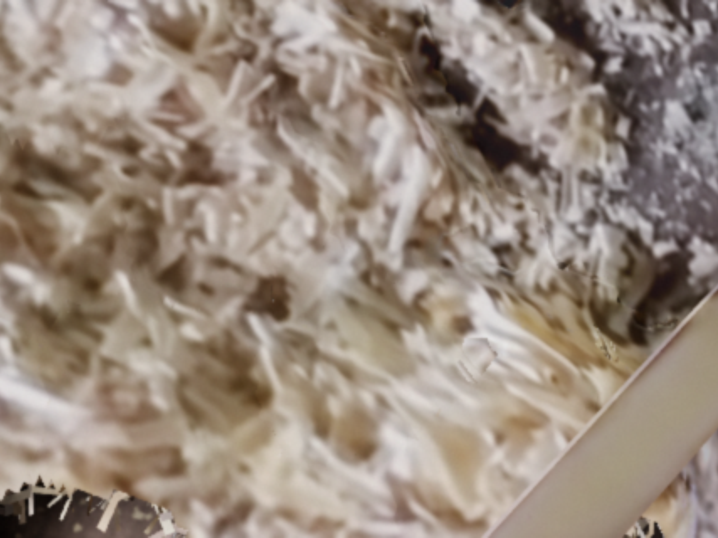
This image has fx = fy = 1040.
what is distance of the long thin beige strip at [624, 434] to the camera
Options: 25 centimetres | 17 centimetres
17 centimetres
For the log: distance between the spot at [21, 58] and the long thin beige strip at [624, 434]?
Options: 13 centimetres | 67 centimetres | 39 centimetres | 22 centimetres
22 centimetres
Does the spot at [142, 496] lie beyond 10 centimetres of the camera?
Options: No | Yes
Yes
nearer the camera? the spot at [392, 411] or the spot at [290, 76]
Options: the spot at [392, 411] | the spot at [290, 76]
the spot at [392, 411]
Guess how far the spot at [301, 46] is from the lens.
Options: 33 centimetres | 71 centimetres | 156 centimetres
33 centimetres
Guess how far the spot at [21, 58] is from the lens.
Options: 66 centimetres | 31 centimetres
31 centimetres
What's the distance to the spot at [278, 158] from the camera position?
Options: 31 centimetres | 15 centimetres
31 centimetres
Report the depth value at the spot at [42, 0].
Options: 134 centimetres | 32 centimetres | 275 centimetres | 65 centimetres
32 centimetres
